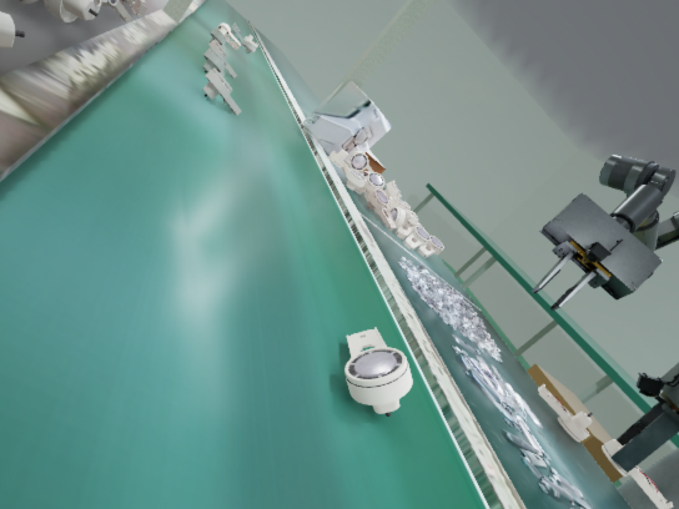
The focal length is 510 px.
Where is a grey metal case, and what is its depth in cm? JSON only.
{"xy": [352, 117], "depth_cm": 121.6}
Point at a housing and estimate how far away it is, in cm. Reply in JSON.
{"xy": [649, 485], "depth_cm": 63.3}
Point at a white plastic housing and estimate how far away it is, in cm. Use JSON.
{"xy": [377, 201], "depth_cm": 105.4}
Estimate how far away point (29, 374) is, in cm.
18.5
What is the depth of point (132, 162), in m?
0.40
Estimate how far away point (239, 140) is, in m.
0.72
